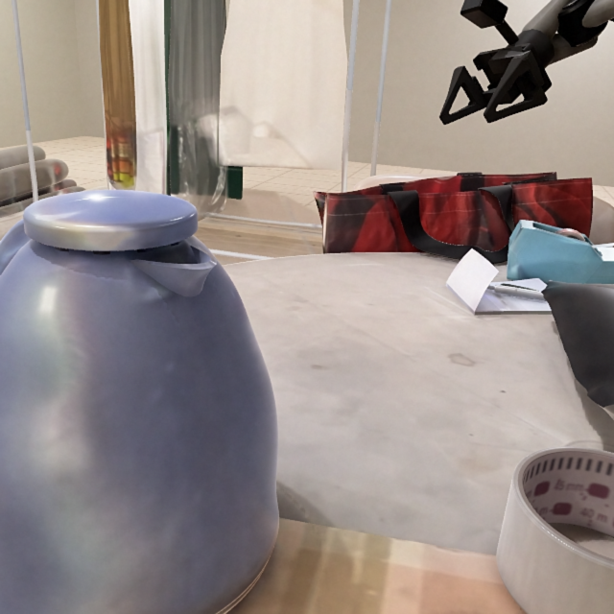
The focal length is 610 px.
The actual distance between the silver pen at (515, 291) and the white paper at (463, 284) is close to 57 millimetres.
Between pixel (574, 582) and pixel (219, 395), the distance is 165 millimetres.
Measured from the camera, pixel (532, 281) is 711 millimetres away.
When pixel (574, 582) and the white paper at (463, 284) are compared by distance to the camera, the closer is pixel (574, 582).
In the comparison between pixel (502, 50) and the silver pen at (515, 291), the closer to the camera is the silver pen at (515, 291).
